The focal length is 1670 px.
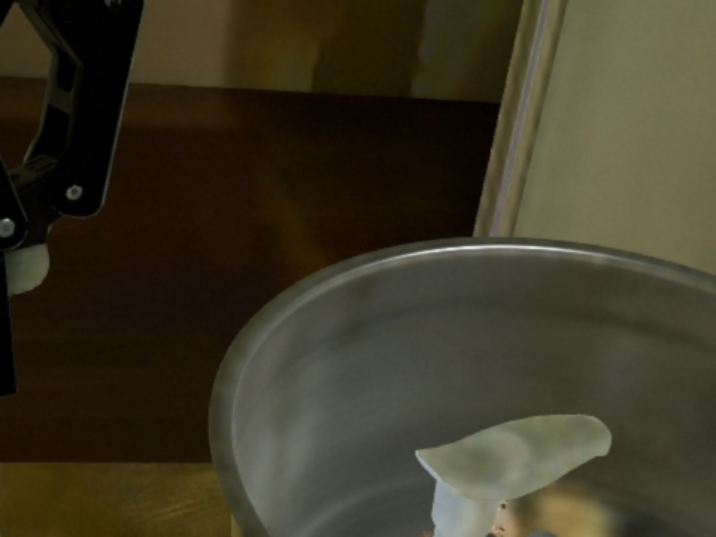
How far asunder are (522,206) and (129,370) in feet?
1.935

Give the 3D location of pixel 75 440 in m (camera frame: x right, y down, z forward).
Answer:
(-0.364, 0.222, 2.147)

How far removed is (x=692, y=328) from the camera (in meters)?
0.633

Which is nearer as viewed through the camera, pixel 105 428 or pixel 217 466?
pixel 217 466

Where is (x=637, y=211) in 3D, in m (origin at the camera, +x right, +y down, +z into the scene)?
(0.364, -0.075, 2.174)

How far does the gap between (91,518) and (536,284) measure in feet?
0.654

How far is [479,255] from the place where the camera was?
62.3 centimetres

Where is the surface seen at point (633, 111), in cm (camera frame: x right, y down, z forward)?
(34.4, -19.7, 208.9)

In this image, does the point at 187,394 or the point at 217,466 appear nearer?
the point at 217,466

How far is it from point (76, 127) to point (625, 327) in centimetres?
29.6

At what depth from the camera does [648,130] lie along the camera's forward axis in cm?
210.8

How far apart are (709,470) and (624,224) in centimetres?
155.9

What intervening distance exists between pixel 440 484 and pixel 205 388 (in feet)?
6.578

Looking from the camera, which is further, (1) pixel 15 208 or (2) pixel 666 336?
(2) pixel 666 336

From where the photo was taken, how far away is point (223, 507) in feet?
2.233

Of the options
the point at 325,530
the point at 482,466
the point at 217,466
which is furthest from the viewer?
the point at 325,530

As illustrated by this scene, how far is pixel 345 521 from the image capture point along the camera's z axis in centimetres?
62.8

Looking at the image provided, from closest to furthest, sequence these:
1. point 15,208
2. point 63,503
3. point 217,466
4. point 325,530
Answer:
1. point 15,208
2. point 217,466
3. point 325,530
4. point 63,503

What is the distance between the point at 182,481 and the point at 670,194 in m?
1.565

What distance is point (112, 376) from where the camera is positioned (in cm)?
227.4

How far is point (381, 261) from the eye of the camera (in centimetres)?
60.3

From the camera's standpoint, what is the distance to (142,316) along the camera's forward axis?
2405 mm

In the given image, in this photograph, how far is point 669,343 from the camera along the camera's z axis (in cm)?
63.8
